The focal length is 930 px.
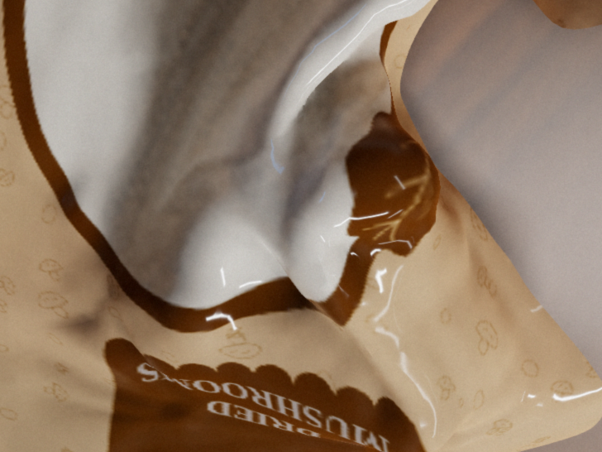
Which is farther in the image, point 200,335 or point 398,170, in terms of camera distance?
point 200,335

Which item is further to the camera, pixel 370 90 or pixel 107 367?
pixel 107 367

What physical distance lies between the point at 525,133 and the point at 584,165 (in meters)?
0.02

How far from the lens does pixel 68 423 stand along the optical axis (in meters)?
0.21

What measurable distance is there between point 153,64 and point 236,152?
0.118ft

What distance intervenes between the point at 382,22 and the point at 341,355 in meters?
0.06

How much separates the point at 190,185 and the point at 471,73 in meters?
0.07

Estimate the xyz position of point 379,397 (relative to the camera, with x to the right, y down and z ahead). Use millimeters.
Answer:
(15, 32, 174)

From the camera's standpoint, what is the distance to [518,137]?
0.676 feet

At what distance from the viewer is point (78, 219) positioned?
0.19m

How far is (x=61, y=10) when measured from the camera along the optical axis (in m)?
0.17

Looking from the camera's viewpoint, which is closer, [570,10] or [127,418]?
[570,10]

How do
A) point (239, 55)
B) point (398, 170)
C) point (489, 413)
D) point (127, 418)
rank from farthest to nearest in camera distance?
point (127, 418), point (489, 413), point (239, 55), point (398, 170)

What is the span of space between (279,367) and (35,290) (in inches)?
2.24

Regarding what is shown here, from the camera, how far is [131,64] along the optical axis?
0.586 ft

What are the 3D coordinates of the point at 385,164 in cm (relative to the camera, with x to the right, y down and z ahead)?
(1.3, -0.9, 14.3)

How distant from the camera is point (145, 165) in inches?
7.23

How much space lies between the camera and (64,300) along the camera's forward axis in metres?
0.20

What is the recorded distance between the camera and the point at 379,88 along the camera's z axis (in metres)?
0.16

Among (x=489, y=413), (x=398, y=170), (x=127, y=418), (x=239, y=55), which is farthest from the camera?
(x=127, y=418)

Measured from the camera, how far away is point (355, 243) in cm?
14.9

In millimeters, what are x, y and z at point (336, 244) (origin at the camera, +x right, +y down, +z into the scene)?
(6, 3, 147)
